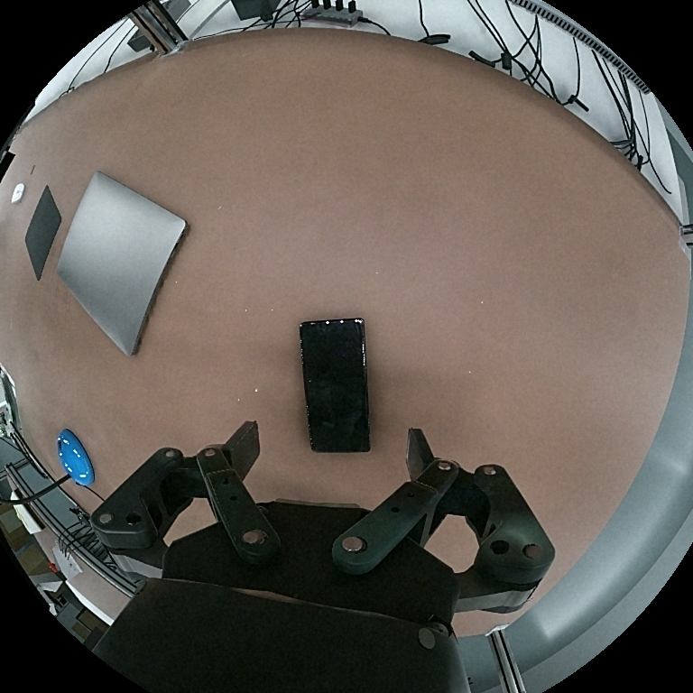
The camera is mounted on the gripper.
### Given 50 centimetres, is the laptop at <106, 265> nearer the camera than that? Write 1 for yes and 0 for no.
1

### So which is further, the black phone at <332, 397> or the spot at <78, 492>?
the spot at <78, 492>

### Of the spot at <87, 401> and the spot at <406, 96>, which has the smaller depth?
the spot at <406, 96>

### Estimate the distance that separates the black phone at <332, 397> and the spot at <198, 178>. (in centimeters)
34.2 centimetres

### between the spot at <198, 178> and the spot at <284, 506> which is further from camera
the spot at <198, 178>

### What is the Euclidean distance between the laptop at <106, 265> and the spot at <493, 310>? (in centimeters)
54.7 centimetres

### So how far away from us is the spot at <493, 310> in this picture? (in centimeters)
29.2 centimetres

